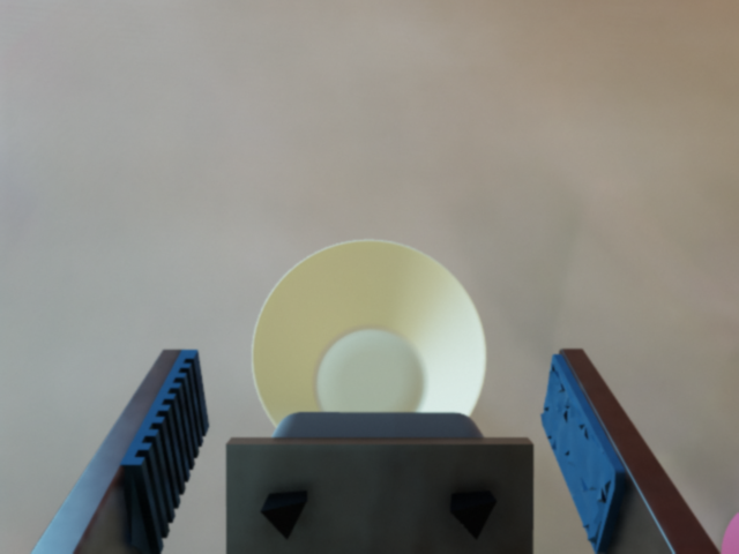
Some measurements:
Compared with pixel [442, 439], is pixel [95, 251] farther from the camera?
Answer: yes
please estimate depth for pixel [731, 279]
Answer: 0.281 m
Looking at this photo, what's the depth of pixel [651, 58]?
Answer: 0.320 m
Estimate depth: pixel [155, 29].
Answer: 0.328 m
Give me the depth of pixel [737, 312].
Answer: 0.276 m
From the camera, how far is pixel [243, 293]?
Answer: 0.281 m
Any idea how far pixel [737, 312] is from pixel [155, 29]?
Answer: 0.338 m
